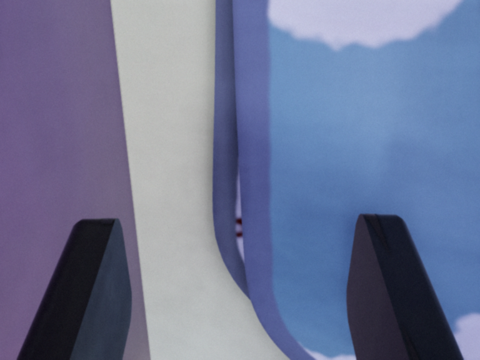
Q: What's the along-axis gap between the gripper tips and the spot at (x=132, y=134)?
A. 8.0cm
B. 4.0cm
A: A
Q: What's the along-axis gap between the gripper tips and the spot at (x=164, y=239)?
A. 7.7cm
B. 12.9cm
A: A
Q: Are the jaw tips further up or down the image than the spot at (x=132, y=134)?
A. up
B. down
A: B
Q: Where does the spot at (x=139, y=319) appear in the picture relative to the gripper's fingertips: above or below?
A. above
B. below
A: B
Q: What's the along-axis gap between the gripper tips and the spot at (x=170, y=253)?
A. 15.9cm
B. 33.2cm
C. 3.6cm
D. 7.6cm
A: D
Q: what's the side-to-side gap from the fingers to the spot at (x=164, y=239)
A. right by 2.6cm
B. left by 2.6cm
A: B
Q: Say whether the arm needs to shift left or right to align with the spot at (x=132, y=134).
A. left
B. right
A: A
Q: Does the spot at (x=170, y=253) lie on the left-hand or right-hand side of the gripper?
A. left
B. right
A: A
